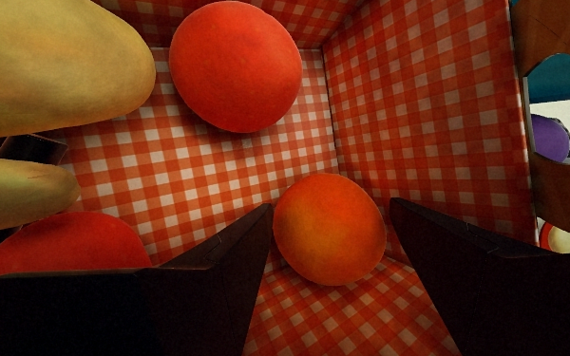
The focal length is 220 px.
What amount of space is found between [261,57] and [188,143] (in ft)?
0.20

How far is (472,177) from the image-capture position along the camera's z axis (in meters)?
0.08

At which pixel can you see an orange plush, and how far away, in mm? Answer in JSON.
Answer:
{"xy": [338, 220], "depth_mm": 94}

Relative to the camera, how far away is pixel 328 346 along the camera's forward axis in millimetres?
89

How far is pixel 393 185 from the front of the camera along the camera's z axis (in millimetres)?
110

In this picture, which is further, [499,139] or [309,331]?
[309,331]

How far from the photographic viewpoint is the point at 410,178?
0.10m

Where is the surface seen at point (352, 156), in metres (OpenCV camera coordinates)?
(0.043, -0.014, 0.127)

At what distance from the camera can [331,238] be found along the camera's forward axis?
0.09 metres

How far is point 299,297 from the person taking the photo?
112 millimetres

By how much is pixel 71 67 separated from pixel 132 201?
63mm

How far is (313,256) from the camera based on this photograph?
0.10 metres

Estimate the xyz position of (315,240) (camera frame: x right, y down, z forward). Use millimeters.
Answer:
(15, 26, 96)

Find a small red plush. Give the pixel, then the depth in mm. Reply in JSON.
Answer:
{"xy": [241, 65], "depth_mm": 68}

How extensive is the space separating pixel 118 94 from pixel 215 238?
0.05m

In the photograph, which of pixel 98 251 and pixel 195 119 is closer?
pixel 98 251

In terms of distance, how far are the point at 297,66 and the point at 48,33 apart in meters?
0.07

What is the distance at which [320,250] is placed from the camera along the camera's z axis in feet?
0.31

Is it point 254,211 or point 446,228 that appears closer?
point 446,228
